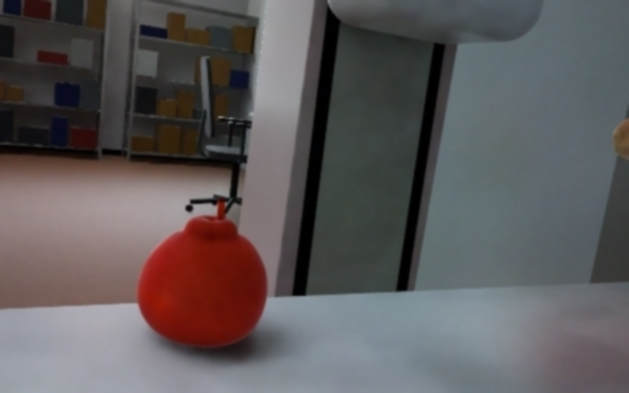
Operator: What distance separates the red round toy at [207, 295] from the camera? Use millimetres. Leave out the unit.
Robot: 345
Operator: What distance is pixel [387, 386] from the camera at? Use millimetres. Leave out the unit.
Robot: 348
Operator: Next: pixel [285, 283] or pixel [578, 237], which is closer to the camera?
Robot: pixel [285, 283]
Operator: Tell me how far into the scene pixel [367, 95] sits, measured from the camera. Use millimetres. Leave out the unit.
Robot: 750
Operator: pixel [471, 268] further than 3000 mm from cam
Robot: no
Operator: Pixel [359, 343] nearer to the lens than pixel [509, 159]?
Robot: yes
